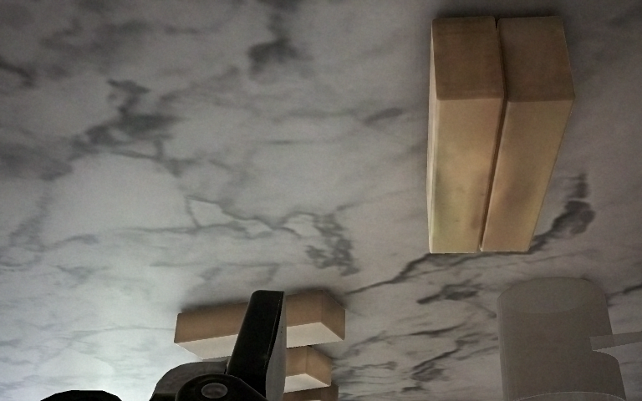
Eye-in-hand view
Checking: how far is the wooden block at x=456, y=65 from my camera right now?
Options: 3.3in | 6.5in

6.5in

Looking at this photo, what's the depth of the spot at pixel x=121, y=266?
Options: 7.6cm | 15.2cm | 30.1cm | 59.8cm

30.1cm

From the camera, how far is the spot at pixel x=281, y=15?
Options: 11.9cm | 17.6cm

17.6cm

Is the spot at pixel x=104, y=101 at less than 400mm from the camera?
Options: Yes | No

Yes

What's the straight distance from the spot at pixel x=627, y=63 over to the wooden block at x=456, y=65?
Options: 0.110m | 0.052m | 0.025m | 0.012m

0.052m

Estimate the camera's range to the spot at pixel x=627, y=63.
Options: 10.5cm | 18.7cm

18.7cm

